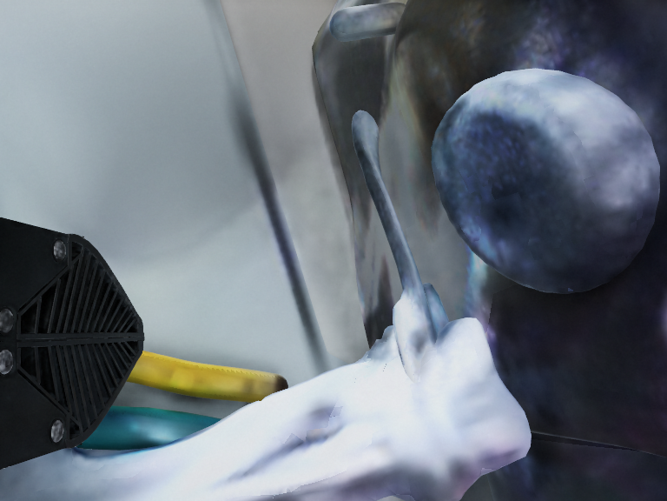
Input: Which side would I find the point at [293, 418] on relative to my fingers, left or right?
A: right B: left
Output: A
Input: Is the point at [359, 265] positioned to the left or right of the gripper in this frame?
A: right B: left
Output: A
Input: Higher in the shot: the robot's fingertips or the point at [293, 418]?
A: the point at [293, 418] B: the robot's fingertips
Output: B
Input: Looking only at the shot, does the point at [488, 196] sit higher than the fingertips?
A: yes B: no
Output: A
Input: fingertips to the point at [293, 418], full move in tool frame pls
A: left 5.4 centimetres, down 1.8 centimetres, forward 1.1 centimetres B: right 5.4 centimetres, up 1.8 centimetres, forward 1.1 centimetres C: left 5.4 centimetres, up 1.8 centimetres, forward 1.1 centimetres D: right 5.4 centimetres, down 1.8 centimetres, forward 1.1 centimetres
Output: D
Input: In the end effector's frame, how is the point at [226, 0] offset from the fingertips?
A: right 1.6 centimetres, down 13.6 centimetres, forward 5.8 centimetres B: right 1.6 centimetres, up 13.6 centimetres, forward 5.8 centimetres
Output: B
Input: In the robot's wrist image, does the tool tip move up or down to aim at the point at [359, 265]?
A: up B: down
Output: A
